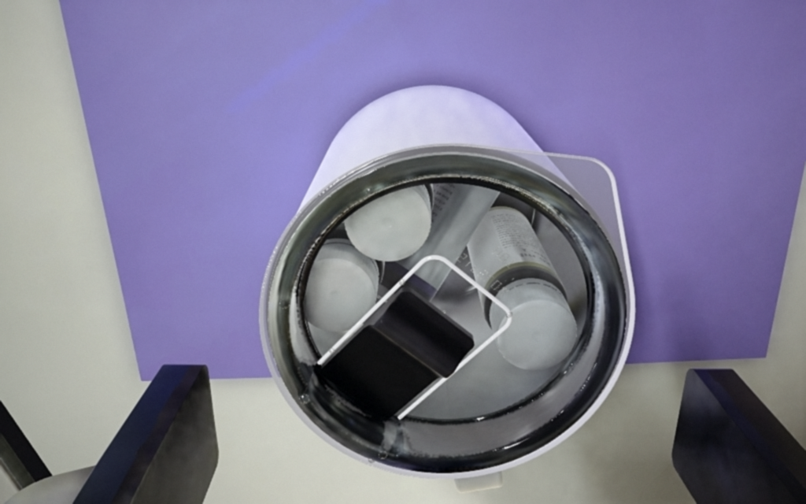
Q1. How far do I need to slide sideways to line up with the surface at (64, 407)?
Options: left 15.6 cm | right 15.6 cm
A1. left 15.6 cm

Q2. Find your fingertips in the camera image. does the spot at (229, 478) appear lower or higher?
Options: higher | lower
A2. lower

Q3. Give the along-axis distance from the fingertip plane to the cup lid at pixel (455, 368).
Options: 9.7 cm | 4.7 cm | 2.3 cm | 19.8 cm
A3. 2.3 cm

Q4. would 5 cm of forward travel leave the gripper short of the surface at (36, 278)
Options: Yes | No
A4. Yes

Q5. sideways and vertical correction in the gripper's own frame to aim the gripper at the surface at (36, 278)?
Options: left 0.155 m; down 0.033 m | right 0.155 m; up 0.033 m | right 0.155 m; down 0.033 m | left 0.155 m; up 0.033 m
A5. left 0.155 m; down 0.033 m

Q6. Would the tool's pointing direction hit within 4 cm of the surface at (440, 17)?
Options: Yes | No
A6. No

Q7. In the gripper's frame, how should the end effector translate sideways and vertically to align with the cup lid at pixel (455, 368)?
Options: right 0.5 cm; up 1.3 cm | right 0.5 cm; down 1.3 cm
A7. right 0.5 cm; down 1.3 cm

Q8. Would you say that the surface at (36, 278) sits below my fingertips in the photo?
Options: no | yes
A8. no

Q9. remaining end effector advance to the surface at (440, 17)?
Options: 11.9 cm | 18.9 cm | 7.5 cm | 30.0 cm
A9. 11.9 cm

